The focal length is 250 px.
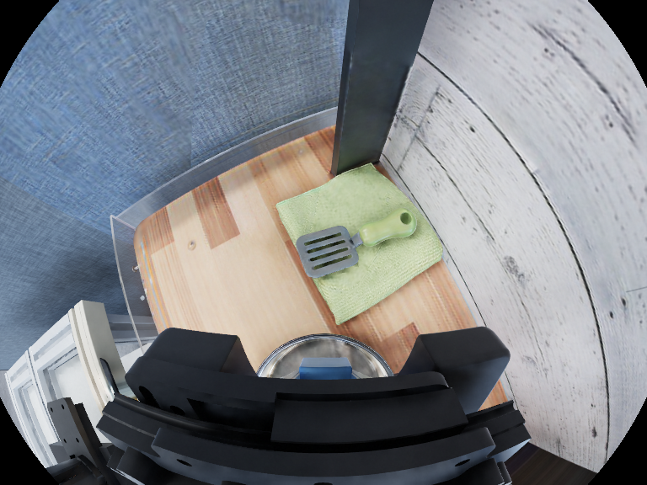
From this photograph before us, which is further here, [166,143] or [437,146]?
[166,143]

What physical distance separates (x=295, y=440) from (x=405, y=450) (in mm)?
15

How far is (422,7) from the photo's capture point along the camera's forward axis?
7.3cm

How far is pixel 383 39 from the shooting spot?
3.43 inches

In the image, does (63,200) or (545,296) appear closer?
(545,296)

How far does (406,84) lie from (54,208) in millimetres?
373

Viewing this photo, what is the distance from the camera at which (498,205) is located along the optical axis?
112 mm

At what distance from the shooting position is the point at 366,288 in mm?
180

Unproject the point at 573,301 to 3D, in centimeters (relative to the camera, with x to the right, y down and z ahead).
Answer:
(12.7, 3.0, 7.7)

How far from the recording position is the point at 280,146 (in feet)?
0.739

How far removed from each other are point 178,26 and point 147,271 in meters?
0.215

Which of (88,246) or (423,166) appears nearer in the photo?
(423,166)

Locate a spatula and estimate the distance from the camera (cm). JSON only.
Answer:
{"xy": [382, 232], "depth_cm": 17.6}

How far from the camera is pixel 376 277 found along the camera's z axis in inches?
7.19

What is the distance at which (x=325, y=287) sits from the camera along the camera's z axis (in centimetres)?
17.9

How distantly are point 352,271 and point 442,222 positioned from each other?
0.079 meters

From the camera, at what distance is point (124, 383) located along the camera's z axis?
18.6 centimetres

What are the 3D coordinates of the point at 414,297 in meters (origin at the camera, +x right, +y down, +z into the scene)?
(0.073, 0.044, 0.186)
